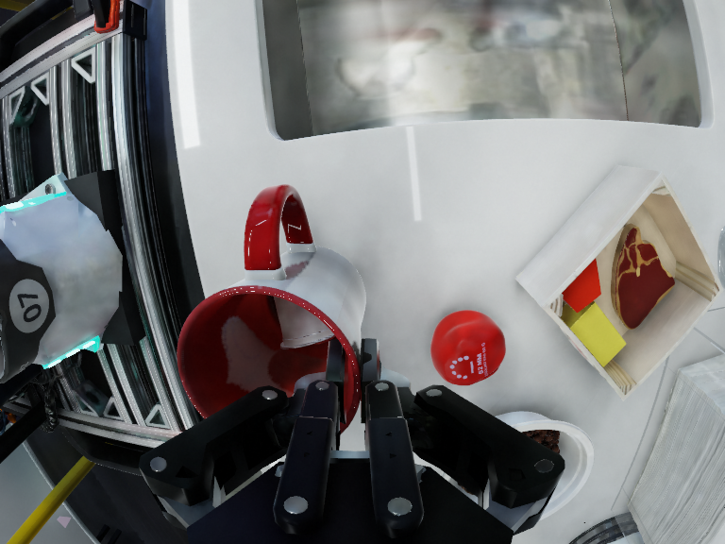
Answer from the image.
the spot at pixel (598,522) depth value (cm) = 38.3
farther target (the spot at pixel (56,179), the spot at pixel (512,524)) = spot at pixel (56,179)
closer to viewer the light wooden box at (594,228) vs the spot at pixel (381,67) = light wooden box at (594,228)
greater camera distance (the spot at pixel (2,296), the steak at (650,280)) = steak at (650,280)
deeper of the spot at pixel (307,161) and the spot at pixel (549,56) = spot at pixel (549,56)
